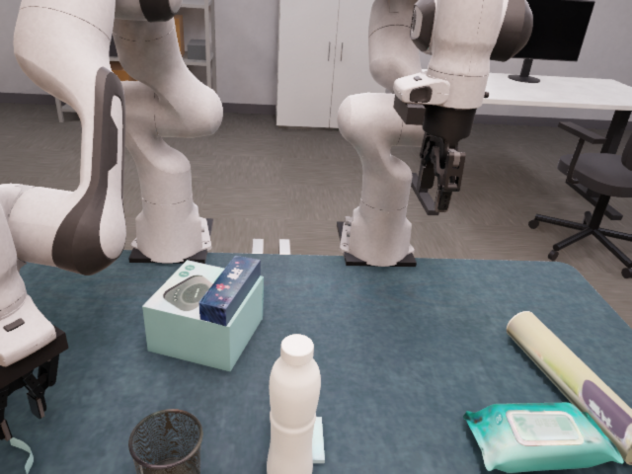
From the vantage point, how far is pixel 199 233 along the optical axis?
1.209 metres

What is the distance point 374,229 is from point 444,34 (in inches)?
21.97

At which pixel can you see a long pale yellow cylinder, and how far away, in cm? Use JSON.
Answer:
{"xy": [555, 358], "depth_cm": 91.0}

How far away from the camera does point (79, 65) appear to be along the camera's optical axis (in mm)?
632

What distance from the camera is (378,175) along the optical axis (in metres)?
1.138

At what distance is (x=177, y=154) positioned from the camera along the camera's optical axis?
3.689 ft

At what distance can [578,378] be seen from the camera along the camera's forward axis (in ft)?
2.844

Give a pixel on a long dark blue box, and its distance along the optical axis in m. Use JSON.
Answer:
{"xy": [234, 280], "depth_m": 0.908}

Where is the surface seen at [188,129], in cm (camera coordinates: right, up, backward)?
(-26.0, 21.8, -105.3)

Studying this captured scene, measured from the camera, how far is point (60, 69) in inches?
24.73

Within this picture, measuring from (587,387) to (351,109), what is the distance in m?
0.670

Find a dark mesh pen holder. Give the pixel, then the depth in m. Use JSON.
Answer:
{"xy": [176, 463], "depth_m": 0.631}

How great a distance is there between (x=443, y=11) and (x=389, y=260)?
0.637 metres

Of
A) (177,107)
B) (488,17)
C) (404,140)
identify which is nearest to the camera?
(488,17)

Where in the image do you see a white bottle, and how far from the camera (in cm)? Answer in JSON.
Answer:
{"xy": [299, 415], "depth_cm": 64.0}

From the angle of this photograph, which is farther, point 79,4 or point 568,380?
point 568,380

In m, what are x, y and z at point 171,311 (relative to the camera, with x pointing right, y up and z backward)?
(-0.245, -0.126, -0.879)

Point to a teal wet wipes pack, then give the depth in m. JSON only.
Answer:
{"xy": [578, 438], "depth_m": 0.758}

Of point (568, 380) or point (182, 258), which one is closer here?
point (568, 380)

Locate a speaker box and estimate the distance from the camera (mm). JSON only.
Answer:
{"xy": [176, 303], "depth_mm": 899}

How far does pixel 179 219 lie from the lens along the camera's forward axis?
1155 mm

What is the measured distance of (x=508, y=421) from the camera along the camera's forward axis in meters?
0.781

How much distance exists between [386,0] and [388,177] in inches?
15.29
